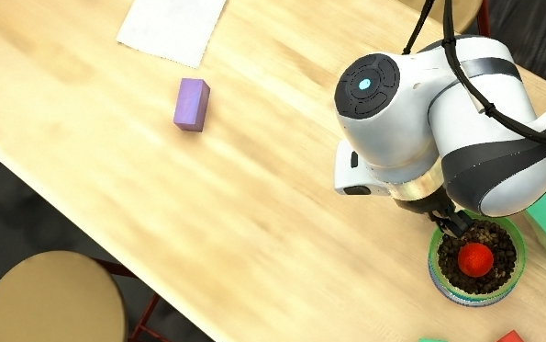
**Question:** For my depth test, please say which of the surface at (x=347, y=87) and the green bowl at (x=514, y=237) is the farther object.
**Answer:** green bowl at (x=514, y=237)

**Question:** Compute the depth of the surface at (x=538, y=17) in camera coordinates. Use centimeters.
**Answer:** 216.6

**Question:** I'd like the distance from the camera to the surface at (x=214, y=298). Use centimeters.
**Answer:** 111.9

